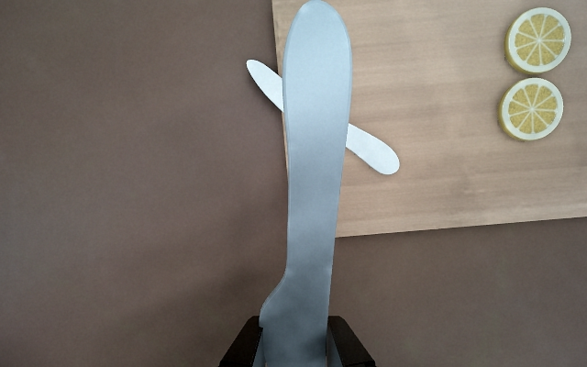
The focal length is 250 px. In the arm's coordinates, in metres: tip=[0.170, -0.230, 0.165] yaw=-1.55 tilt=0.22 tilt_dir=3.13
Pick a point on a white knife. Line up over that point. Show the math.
White knife: at (359, 141)
Spot straight below the gripper: (295, 238)
Offset right in the picture ≈ 0.062 m
Offset up in the picture ≈ 0.098 m
Picture right, in the arm's axes = (cos(yaw), sin(yaw)) = (cos(-1.55), sin(-1.55)) = (0.021, -1.000)
Picture up, in the arm's axes = (-sin(yaw), cos(yaw)) = (1.000, 0.021)
Move = offset right * picture right + offset up * picture up = 0.062 * (0.021, -1.000) + 0.098 * (1.000, 0.021) = (0.099, -0.060) m
Goal = tip + move = (0.170, -0.230) + (0.099, -0.060) = (0.269, -0.290) m
Length of the move = sqrt(0.099^2 + (-0.060)^2) = 0.116 m
Lined up before moving (within 0.02 m)? 0.116 >= 0.02, so no
